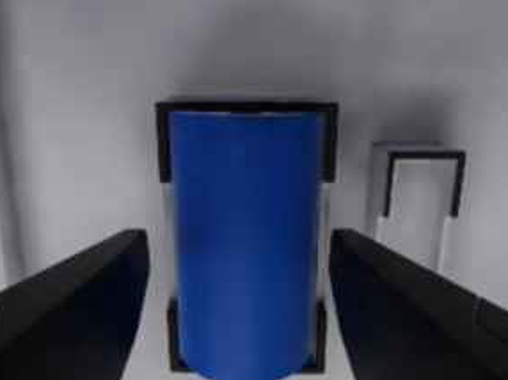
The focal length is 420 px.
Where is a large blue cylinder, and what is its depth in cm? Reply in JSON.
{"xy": [240, 176], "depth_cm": 7.8}
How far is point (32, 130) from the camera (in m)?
0.11
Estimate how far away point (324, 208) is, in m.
0.10
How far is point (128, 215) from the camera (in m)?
0.12
